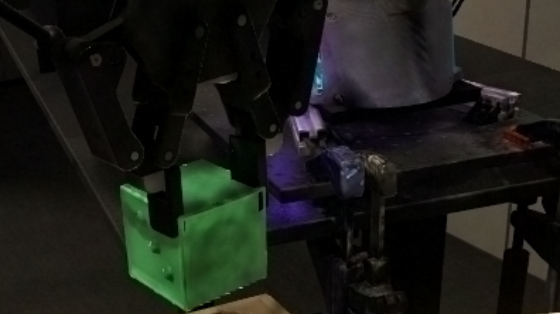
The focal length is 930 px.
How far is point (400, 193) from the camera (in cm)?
81.2
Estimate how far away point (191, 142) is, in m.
0.979
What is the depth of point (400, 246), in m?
0.918
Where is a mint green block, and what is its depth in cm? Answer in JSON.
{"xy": [222, 246], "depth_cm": 47.1}
